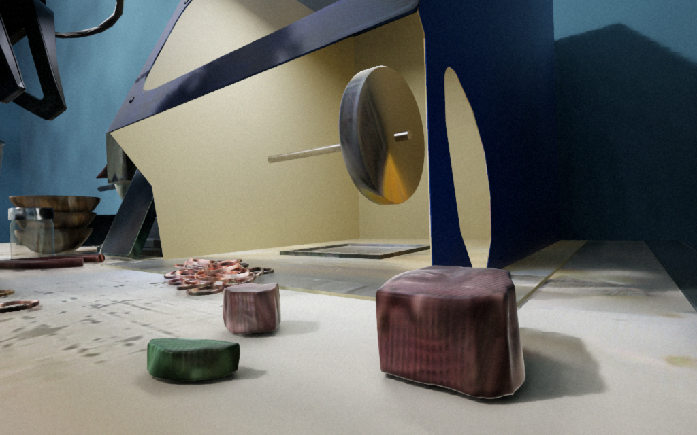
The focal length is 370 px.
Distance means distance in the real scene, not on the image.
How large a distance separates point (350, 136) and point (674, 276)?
24.9 centimetres

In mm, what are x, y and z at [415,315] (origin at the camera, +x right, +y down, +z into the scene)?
(15, 23, 84)

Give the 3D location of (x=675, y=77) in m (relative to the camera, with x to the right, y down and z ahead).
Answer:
(0.431, -0.185, 0.485)

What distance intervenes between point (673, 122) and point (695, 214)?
0.408 ft

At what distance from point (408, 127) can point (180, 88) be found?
23.7 centimetres

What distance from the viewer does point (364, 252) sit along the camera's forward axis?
393mm

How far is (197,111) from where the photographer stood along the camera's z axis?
0.427 meters

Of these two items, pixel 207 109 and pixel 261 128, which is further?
pixel 261 128

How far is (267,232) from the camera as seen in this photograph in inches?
19.89

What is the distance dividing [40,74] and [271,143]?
0.974 ft

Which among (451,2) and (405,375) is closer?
(405,375)

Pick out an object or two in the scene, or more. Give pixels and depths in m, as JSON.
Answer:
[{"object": "polishing wheel", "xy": [371, 153], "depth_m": 0.353}, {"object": "green leaf-shaped block", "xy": [177, 355], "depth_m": 0.092}, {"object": "red handled pliers", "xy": [5, 265], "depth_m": 0.349}, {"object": "reddish-brown block", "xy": [460, 342], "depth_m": 0.079}]

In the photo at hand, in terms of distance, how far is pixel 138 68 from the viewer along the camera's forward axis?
54.97 inches

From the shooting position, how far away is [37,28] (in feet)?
0.768

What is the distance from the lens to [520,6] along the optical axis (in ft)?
1.064

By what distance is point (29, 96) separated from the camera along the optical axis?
231 millimetres

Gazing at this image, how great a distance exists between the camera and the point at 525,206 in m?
0.319

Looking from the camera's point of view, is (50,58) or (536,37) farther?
(536,37)
